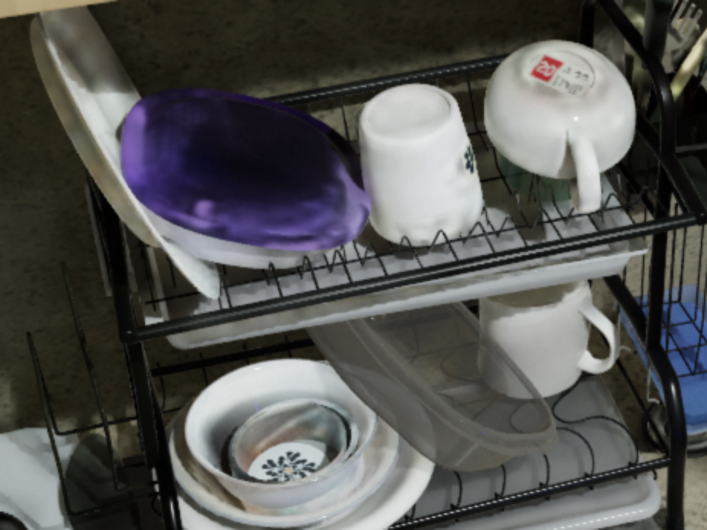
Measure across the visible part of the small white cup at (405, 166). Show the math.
Actual size ≈ 8.1 cm
Edges: (361, 174), (473, 155)
Size in the image = sqrt((473 - 361)^2 + (174 - 155)^2) = 114 px
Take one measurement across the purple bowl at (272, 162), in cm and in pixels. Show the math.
Actual size ≈ 17.9 cm
Edges: (120, 144), (367, 194)
Size in the image = sqrt((367 - 120)^2 + (194 - 144)^2) = 252 px
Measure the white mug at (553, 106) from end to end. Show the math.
Actual size ≈ 11.1 cm
Edges: (499, 65), (622, 157)
Size in the image = sqrt((622 - 499)^2 + (157 - 65)^2) = 154 px
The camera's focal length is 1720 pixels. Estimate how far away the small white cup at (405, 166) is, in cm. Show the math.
Distance = focal length * actual size / size in the image = 1720 * 8.1 / 114 = 122.2 cm
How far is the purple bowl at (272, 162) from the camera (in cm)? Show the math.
Distance = focal length * actual size / size in the image = 1720 * 17.9 / 252 = 122.2 cm
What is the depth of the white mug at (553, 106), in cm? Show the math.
Distance = focal length * actual size / size in the image = 1720 * 11.1 / 154 = 124.0 cm
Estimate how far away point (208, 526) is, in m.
1.296
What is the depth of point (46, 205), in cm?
138.5
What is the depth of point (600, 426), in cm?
146.9
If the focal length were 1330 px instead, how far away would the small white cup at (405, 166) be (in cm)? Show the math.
Distance = focal length * actual size / size in the image = 1330 * 8.1 / 114 = 94.5 cm
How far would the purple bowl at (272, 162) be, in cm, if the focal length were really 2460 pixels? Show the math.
Distance = focal length * actual size / size in the image = 2460 * 17.9 / 252 = 174.7 cm
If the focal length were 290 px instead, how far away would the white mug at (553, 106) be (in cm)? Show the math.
Distance = focal length * actual size / size in the image = 290 * 11.1 / 154 = 20.9 cm
